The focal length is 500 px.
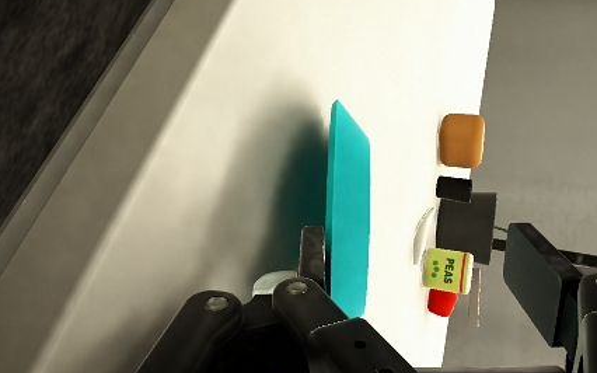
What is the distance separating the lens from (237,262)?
16.0 centimetres

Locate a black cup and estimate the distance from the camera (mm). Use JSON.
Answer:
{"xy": [447, 188], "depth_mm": 592}

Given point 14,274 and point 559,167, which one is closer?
point 14,274

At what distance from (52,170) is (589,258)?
1041 mm

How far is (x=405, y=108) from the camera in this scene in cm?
38.5

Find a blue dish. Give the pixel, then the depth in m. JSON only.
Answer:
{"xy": [348, 288], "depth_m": 0.157}

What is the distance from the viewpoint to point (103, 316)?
10.7cm

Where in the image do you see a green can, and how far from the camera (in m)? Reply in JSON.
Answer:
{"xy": [447, 262], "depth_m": 0.553}

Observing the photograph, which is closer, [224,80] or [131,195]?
[131,195]

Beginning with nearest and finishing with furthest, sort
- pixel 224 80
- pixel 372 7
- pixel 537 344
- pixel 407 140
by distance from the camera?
pixel 224 80 → pixel 372 7 → pixel 407 140 → pixel 537 344

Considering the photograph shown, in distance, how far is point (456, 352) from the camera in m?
1.60

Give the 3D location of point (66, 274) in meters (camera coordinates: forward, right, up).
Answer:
(0.103, -0.047, -0.018)

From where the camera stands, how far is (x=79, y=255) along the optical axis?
0.10 metres

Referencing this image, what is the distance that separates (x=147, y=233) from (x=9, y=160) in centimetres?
100.3

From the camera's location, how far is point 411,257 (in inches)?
19.00

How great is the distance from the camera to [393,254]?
0.40 meters

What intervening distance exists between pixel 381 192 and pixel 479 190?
163.1 centimetres

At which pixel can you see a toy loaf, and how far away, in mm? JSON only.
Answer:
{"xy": [458, 128], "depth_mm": 560}

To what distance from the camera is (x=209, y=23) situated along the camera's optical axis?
5.49 inches

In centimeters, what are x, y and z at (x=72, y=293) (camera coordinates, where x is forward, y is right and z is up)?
(10.0, -4.5, -2.1)

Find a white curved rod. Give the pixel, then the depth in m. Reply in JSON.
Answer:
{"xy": [422, 229], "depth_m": 0.488}

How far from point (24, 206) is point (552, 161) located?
1.95m
